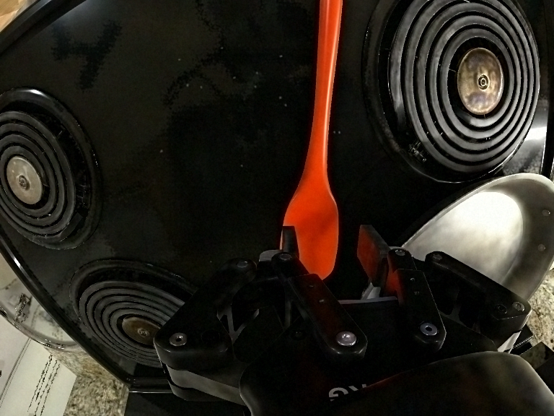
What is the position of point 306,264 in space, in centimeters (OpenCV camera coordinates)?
(2.9, 5.5, 26.8)

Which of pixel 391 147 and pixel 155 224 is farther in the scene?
pixel 155 224

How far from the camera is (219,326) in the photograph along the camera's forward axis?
8.0 centimetres

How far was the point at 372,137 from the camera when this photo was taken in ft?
0.745

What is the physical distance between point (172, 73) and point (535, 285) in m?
0.512

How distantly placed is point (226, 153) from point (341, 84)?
108 mm

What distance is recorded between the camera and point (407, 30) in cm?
16.7

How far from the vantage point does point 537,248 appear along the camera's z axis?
0.270 metres

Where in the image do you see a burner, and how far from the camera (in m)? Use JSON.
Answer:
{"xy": [147, 319], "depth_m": 0.305}

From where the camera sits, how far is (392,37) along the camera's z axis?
20.1 cm

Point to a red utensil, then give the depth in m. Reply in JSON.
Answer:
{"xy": [317, 208], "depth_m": 0.243}

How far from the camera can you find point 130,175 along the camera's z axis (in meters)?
0.228

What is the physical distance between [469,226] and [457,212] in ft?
0.105

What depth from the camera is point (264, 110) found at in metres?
0.211

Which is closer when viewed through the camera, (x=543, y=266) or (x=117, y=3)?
(x=117, y=3)

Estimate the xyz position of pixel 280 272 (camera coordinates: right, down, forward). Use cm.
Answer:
(0.1, 2.6, 11.1)

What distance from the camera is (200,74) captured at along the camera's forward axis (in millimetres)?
192

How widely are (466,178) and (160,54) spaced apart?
1.009ft
